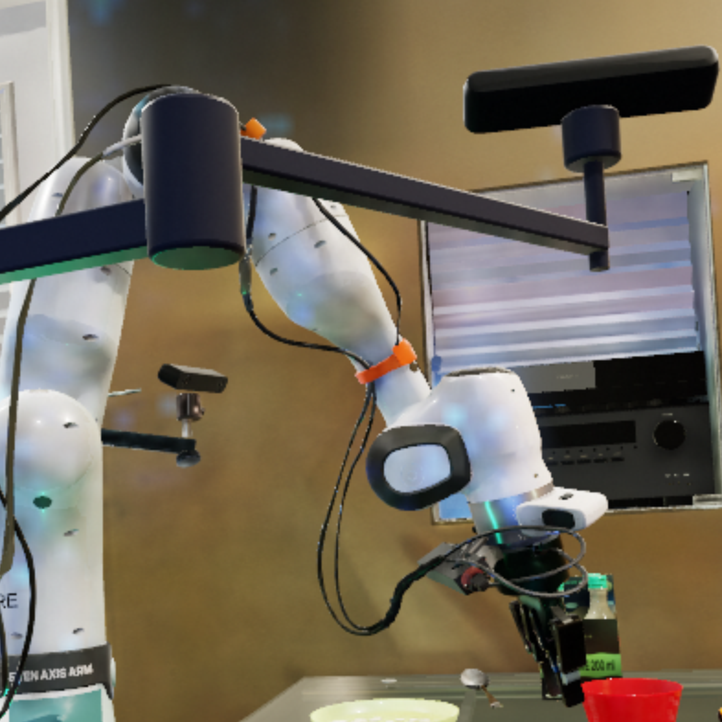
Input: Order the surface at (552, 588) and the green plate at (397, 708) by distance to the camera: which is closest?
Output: surface at (552, 588)
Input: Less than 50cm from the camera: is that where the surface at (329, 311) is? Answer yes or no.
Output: no
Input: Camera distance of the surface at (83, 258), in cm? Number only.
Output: 50.7
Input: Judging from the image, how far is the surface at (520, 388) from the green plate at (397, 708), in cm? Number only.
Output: 51.8
